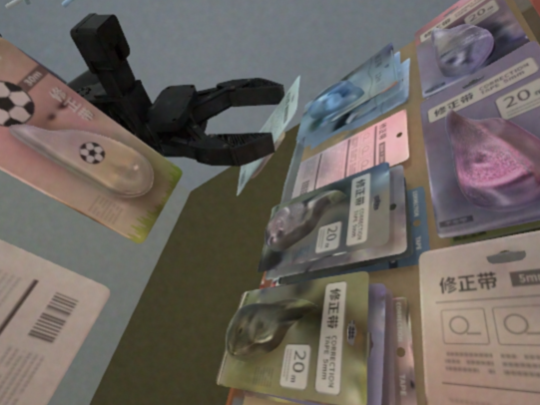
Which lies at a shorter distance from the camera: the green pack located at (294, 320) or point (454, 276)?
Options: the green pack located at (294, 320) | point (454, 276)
point (454, 276)
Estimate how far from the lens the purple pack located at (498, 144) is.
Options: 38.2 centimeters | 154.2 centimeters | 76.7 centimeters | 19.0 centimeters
19.0 centimeters
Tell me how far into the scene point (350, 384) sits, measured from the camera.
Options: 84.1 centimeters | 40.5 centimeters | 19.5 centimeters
19.5 centimeters
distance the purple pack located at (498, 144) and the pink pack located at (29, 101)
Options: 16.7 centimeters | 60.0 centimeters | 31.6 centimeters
31.6 centimeters
